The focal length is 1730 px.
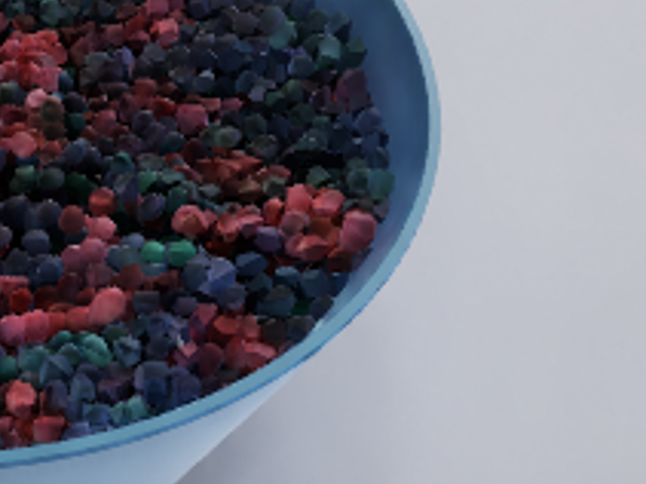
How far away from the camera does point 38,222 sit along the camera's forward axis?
31.7cm

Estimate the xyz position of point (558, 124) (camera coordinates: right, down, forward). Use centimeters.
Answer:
(5.6, -2.8, 41.3)

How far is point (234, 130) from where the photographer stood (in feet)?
1.06

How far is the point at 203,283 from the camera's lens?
0.977ft

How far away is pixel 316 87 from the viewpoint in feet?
1.08

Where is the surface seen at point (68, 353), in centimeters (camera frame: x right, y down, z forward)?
(-4.3, 1.9, 29.3)

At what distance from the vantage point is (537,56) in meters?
0.43

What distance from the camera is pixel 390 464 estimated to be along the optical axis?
1.093ft

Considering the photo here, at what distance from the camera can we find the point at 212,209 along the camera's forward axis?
1.035 feet

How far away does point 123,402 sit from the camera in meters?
0.29

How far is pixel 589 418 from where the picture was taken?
0.35m

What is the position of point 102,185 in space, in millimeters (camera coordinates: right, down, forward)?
(-42, -11, 326)
